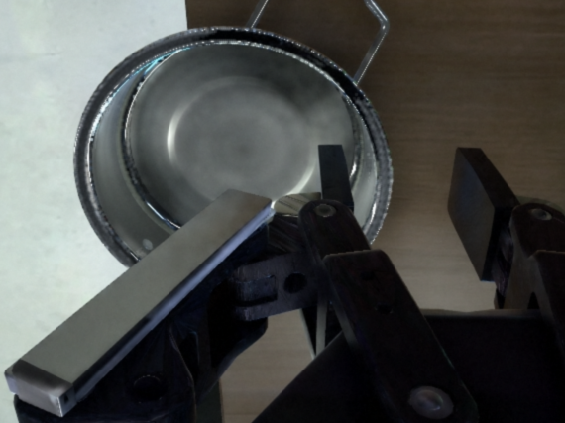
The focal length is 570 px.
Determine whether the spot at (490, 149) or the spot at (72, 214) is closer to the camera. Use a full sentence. Measured from the camera, the closer of the spot at (490, 149) and the spot at (72, 214) is the spot at (490, 149).
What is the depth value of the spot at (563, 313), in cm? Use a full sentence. The scene depth at the spot at (563, 313) is 8.6 cm.
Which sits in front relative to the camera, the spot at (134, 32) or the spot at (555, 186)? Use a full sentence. Depth-wise, of the spot at (134, 32) and the spot at (555, 186), the nearer is the spot at (555, 186).
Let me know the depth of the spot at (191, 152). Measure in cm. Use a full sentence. Seen from the camera, the spot at (191, 152) lies at a depth of 20.7 cm.
